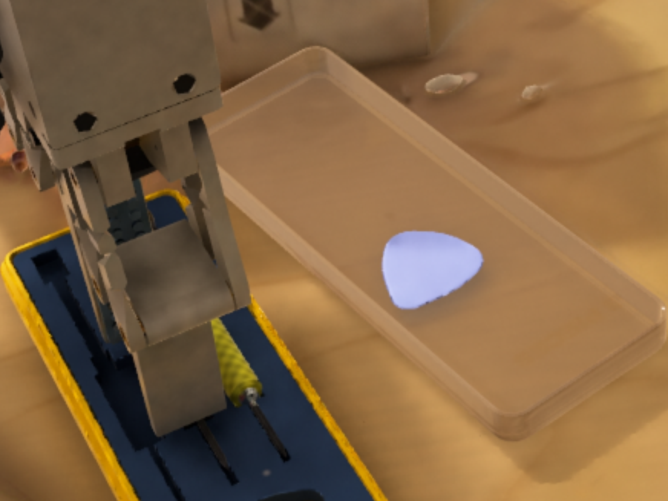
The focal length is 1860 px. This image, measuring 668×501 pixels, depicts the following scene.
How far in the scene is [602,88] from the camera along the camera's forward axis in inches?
23.85

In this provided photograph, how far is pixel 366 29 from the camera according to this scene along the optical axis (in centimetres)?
61.7

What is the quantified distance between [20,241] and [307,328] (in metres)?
0.10

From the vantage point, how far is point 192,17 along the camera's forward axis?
38.9 centimetres

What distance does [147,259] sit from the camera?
44.6cm

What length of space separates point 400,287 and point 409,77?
0.333 feet

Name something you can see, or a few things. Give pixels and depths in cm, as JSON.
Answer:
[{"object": "clear case lid", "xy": [370, 173], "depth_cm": 58.4}, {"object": "light blue pick", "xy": [411, 268], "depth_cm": 55.0}, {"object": "yellow screwdriver case", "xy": [98, 449], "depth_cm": 50.4}]

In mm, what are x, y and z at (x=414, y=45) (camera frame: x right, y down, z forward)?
(27, -69, 623)

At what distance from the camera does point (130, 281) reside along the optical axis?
0.44m

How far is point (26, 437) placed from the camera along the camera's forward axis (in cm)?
52.3

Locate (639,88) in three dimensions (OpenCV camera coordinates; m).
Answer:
(0.099, -0.052, 0.604)

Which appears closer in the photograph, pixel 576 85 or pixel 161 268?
pixel 161 268

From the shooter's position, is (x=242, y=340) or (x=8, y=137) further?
(x=8, y=137)

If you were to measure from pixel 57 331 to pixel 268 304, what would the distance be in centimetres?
6.3

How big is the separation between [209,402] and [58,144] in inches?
4.76

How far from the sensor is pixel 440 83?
61.1 cm

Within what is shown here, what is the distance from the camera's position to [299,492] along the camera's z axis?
0.48 metres

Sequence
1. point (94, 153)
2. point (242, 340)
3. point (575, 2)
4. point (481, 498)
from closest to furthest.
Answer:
point (94, 153) → point (481, 498) → point (242, 340) → point (575, 2)
